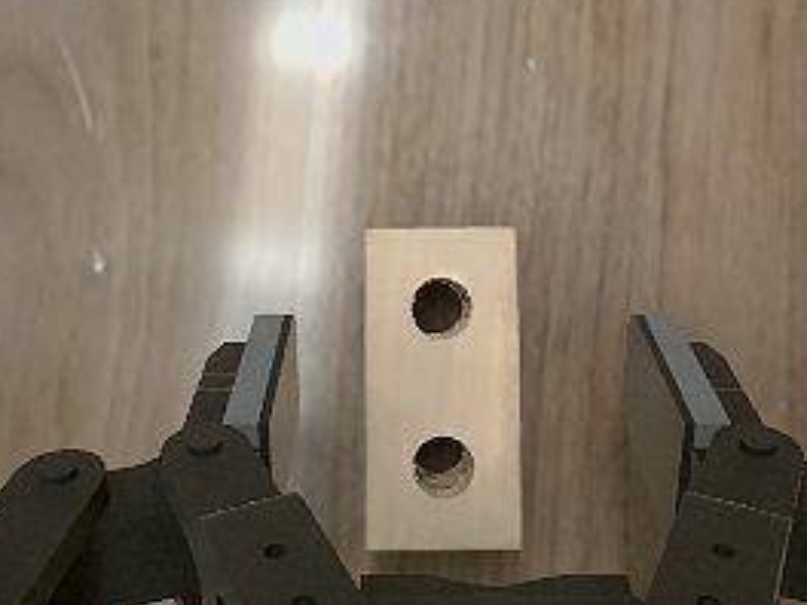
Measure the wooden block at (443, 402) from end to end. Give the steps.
Physical size ≈ 6.0 cm
Opposite edges: (443, 229), (443, 549)
Size in the image = 549 − 229 = 320 px
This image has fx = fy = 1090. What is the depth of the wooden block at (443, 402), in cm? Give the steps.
Depth = focal length × physical size ÷ size in the image = 1090 × 6.0 ÷ 320 = 20.4 cm
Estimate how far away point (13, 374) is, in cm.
23.7
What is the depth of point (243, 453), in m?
0.145
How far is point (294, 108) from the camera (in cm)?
24.2
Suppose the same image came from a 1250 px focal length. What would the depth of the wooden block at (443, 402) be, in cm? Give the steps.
Depth = focal length × physical size ÷ size in the image = 1250 × 6.0 ÷ 320 = 23.4 cm
